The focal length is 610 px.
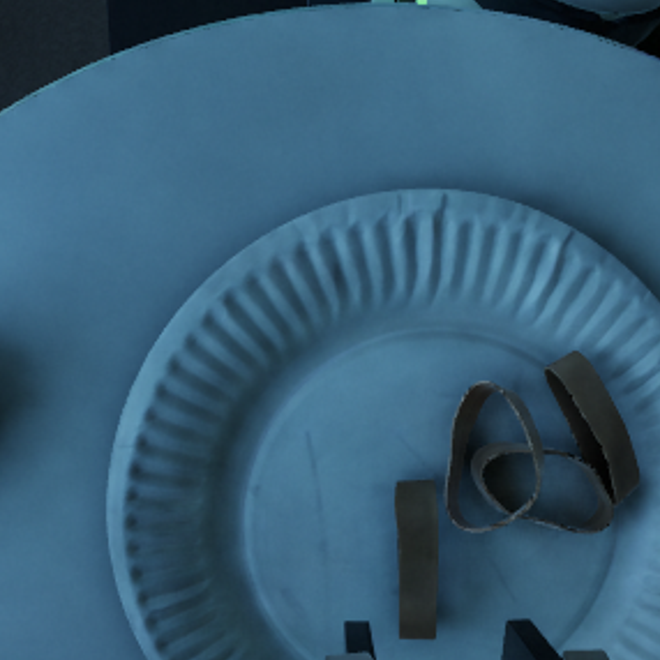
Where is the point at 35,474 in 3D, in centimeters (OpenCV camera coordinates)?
(-11.1, 5.0, 20.8)

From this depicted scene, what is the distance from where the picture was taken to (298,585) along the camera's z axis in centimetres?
20.1

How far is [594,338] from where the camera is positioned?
0.202 metres

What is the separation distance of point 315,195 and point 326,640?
0.523ft

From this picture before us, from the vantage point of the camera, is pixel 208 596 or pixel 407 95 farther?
pixel 407 95

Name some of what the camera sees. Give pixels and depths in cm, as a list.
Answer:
- rubber band (418, 571): 18.5 cm

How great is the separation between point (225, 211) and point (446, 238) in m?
0.077

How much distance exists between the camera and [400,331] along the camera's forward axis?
21.0 cm

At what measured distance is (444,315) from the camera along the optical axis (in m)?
0.210

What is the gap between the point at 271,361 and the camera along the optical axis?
20.3cm

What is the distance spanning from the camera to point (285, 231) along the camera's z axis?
7.67 inches

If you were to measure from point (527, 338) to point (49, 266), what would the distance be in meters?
0.175

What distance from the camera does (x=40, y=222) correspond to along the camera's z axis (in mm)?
215

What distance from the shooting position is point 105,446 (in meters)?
0.208

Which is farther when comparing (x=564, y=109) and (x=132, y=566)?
(x=564, y=109)

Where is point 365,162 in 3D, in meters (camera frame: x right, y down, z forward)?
(0.012, -0.061, 0.216)

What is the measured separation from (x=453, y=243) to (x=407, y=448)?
0.233ft

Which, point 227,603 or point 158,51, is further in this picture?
point 158,51
